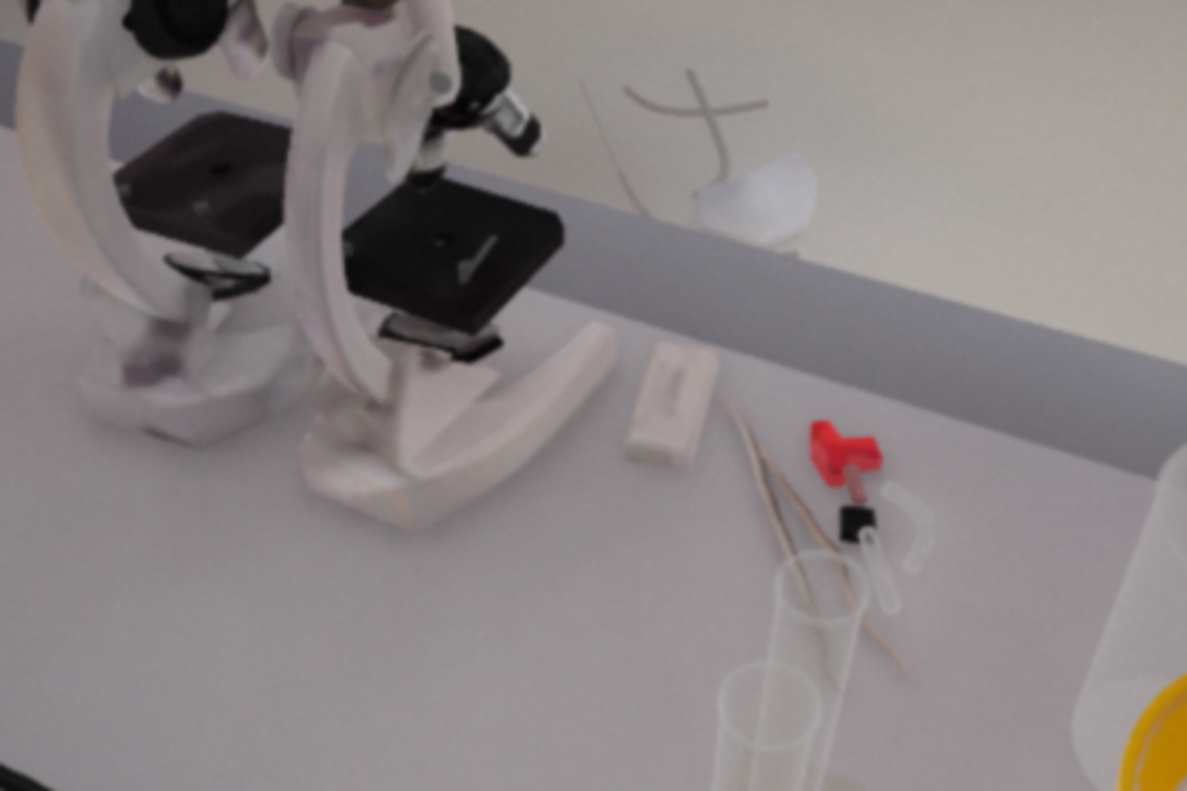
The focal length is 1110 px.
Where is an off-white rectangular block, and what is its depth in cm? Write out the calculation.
Position in the image: (676, 365)
Edges: (638, 396), (705, 414)
Size in pixels = sqrt((705 - 638)^2 + (414 - 396)^2) = 69 px
Real size ≈ 3.5 cm
Depth = focal length * real size / size in pixels = 1110 * 3.5 / 69 = 56.3 cm
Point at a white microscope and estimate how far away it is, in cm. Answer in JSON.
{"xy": [351, 75], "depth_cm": 40.3}
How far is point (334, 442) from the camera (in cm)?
50.4
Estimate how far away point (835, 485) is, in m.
0.53
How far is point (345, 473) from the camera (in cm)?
49.8
